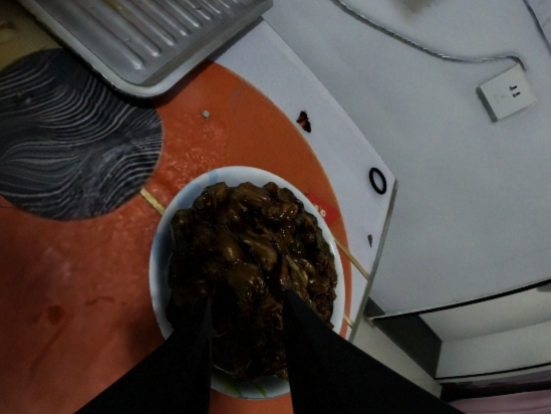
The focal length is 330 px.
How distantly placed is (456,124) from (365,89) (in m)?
0.208

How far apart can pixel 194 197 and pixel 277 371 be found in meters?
0.140

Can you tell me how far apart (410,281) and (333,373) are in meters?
1.076

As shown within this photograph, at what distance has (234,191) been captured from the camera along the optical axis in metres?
0.254

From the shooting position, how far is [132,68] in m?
0.281

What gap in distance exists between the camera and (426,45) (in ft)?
1.734

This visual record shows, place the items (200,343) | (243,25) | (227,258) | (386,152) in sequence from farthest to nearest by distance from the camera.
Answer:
(386,152) > (243,25) > (227,258) > (200,343)

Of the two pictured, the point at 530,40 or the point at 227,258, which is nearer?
the point at 227,258

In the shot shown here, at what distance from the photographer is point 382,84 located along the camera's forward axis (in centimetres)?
62.3

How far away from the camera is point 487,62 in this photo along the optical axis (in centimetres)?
49.5

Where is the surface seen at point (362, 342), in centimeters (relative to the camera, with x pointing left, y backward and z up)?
(-34.4, -119.1, -52.8)

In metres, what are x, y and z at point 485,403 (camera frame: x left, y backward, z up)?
(-1.017, -1.175, -0.951)

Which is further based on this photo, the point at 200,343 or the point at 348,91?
the point at 348,91

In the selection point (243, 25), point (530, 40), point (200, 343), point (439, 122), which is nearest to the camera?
point (200, 343)

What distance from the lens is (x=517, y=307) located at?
1207 mm

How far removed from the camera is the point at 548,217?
642 mm

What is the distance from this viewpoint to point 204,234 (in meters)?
0.206

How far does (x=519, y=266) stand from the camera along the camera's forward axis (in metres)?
0.784

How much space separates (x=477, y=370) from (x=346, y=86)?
154.5 centimetres

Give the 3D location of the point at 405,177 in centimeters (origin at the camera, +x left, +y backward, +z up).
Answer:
(-31.7, -75.7, 6.9)

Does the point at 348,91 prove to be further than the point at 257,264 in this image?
Yes

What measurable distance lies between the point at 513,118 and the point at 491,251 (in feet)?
1.361

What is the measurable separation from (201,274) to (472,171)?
69.5cm
